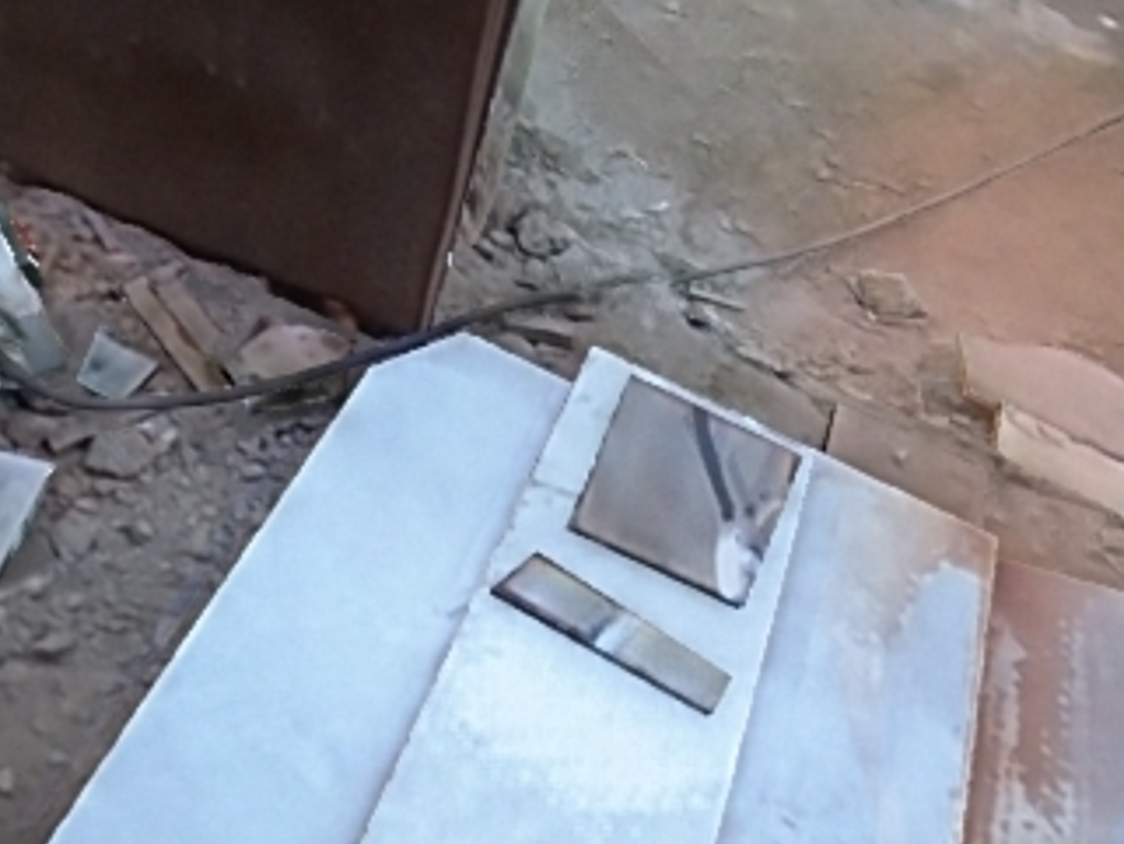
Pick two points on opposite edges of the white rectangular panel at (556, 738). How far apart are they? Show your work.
True size ≈ 16.1 cm
Edge pixels: (434, 682), (720, 814)
Size in pixels = √((720 - 434)² + (814 - 682)²) = 315 px
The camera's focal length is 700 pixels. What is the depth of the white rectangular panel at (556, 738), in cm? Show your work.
Distance = focal length · true size / size in pixels = 700 · 16.1 / 315 = 35.8 cm
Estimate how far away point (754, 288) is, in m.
0.741
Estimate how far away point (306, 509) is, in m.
0.416
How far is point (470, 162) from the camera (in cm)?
40.2
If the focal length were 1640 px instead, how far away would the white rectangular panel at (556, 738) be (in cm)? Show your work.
Distance = focal length · true size / size in pixels = 1640 · 16.1 / 315 = 83.8 cm
